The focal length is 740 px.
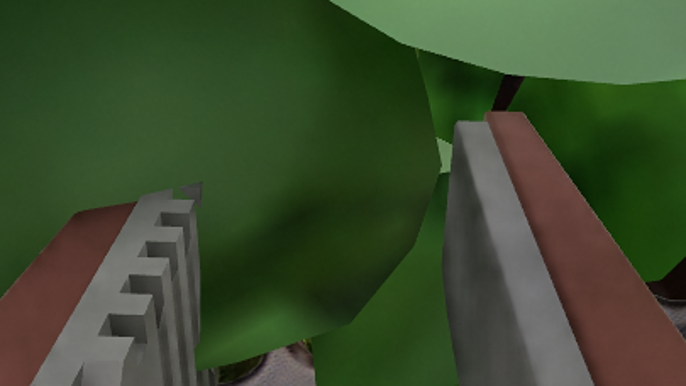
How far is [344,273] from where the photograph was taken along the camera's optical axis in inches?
2.45

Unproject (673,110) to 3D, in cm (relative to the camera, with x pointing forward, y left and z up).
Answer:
(7.8, -3.5, 0.9)

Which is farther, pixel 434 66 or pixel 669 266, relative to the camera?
pixel 434 66

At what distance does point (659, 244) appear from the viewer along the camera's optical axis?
0.063 metres

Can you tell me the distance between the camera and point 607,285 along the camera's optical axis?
0.149 ft

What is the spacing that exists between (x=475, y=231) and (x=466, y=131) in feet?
0.046

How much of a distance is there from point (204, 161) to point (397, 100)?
0.062 feet

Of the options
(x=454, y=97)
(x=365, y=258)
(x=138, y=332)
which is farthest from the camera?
(x=454, y=97)

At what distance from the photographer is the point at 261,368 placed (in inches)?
6.88

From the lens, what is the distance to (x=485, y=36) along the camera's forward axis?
0.046m

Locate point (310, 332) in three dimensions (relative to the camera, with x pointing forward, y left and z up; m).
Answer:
(0.061, 0.003, -0.011)

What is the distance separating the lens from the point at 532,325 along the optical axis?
0.043 metres

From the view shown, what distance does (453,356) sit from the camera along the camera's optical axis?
6.9 cm

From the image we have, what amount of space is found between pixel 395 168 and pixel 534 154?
0.012m

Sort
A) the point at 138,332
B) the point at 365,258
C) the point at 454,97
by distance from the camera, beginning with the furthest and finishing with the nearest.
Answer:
1. the point at 454,97
2. the point at 365,258
3. the point at 138,332

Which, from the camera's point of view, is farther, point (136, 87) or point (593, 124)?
point (593, 124)

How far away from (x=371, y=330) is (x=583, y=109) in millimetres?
36

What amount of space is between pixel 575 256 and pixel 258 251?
0.95 inches

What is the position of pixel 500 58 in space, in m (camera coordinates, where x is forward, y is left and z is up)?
(0.047, -0.010, 0.009)

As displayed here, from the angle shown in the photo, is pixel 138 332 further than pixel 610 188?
No

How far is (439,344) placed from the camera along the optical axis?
0.070 m

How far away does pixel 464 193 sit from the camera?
0.211 ft
